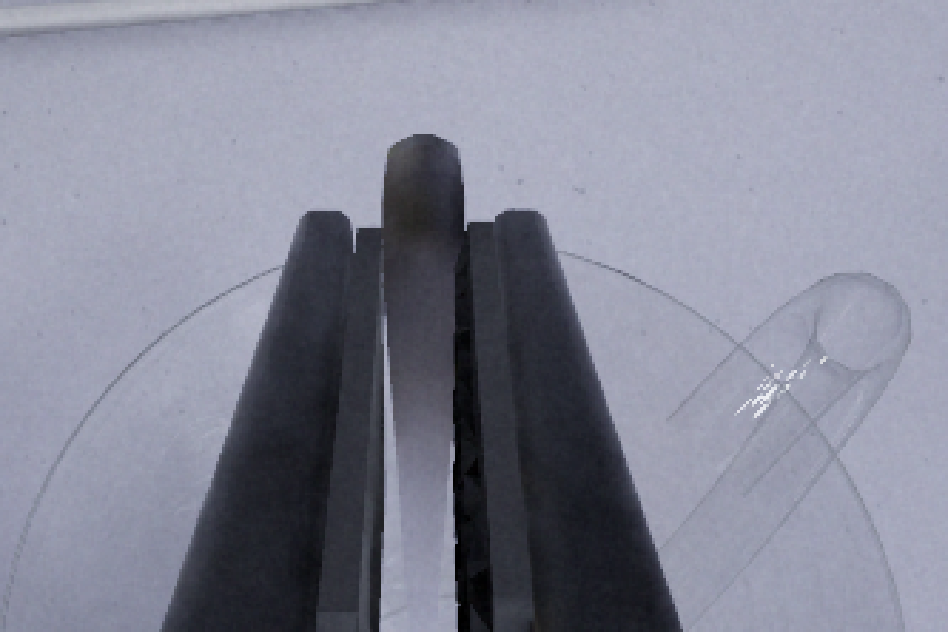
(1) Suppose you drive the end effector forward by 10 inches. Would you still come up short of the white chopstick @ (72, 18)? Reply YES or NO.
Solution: NO
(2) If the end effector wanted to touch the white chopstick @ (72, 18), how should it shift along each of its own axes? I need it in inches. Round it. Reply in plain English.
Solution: The hand-frame displacement from the fingertips to the white chopstick @ (72, 18) is 3 inches to the left, 1 inch down and 8 inches forward.
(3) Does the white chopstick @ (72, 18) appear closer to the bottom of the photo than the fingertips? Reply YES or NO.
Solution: NO.
